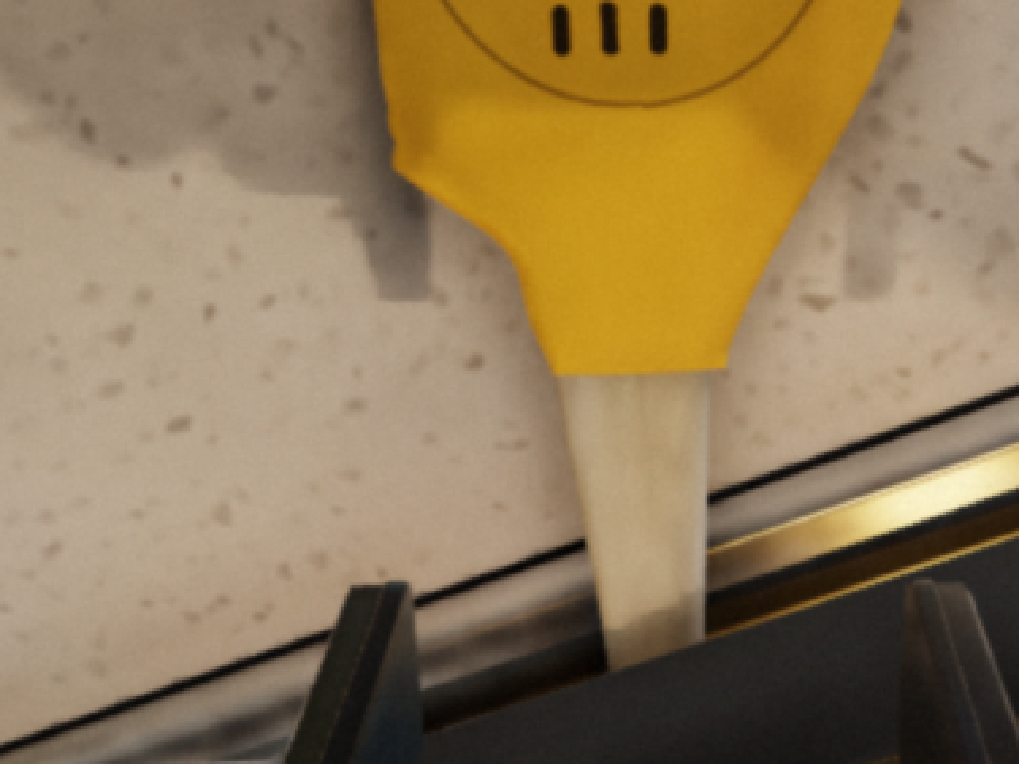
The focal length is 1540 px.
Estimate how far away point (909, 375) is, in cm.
21.7
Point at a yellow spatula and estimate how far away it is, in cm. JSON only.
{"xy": [630, 20], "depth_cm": 17.5}
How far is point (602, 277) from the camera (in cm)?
19.1
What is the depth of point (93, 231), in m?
0.204
